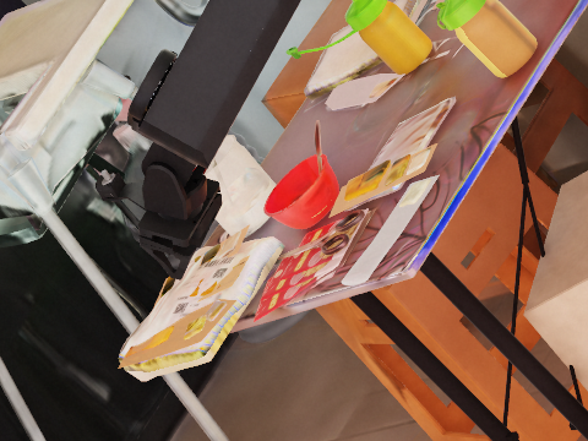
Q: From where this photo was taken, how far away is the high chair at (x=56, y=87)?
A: About 5.26 m
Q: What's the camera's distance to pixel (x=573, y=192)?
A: About 4.06 m
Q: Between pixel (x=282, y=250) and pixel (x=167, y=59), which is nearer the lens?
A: Pixel (x=167, y=59)
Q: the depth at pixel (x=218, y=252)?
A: About 3.88 m
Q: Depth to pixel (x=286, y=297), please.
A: About 3.71 m
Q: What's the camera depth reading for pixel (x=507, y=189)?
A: About 4.34 m
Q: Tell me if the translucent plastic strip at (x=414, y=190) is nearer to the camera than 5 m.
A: Yes
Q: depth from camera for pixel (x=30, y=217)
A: About 5.27 m
